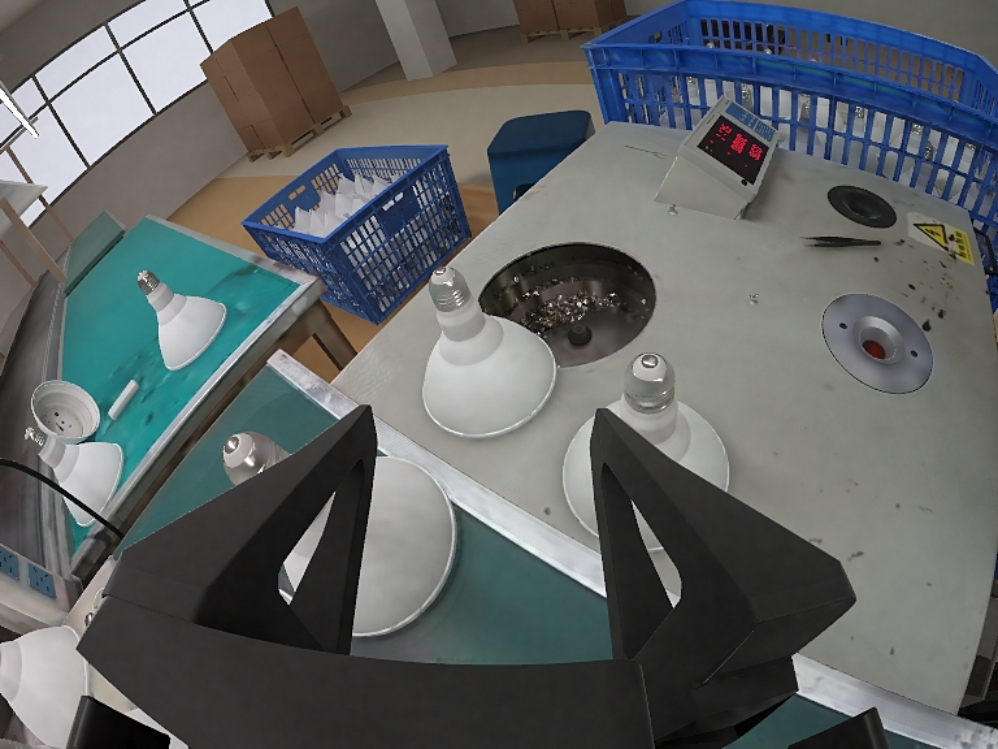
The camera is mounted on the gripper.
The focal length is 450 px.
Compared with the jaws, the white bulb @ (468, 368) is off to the left.
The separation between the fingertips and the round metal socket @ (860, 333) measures 39.6 cm.
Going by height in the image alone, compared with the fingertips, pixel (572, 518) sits lower.
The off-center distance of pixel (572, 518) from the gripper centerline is 5.6 cm to the right.
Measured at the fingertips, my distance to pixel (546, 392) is 24.7 cm.
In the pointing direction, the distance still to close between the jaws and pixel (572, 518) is 9.5 cm.
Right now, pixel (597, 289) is 44.8 cm from the gripper tips.
